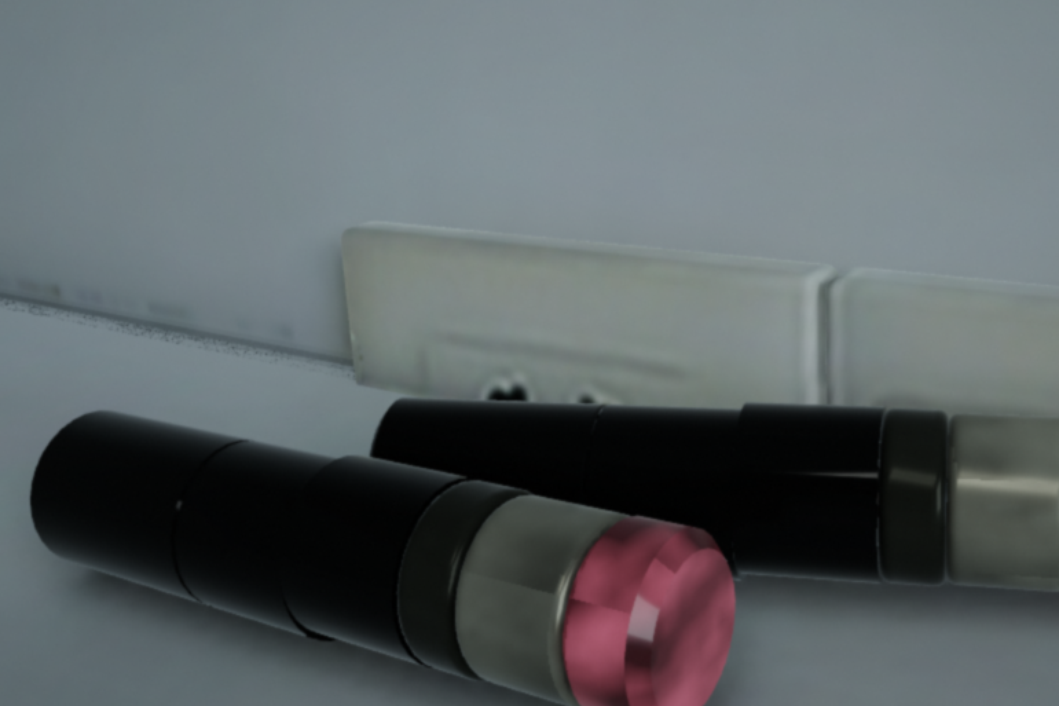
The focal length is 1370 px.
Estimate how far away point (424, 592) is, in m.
0.122
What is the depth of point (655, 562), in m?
0.113
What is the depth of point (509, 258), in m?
0.200
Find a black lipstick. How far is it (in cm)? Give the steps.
Location: (222, 512)
Edges: (177, 595), (211, 432)
Apparent size = √((211 − 177)² + (595 − 432)²) = 167 px
Real size ≈ 1.8 cm
Depth = focal length × real size / apparent size = 1370 × 1.8 / 167 = 14.8 cm
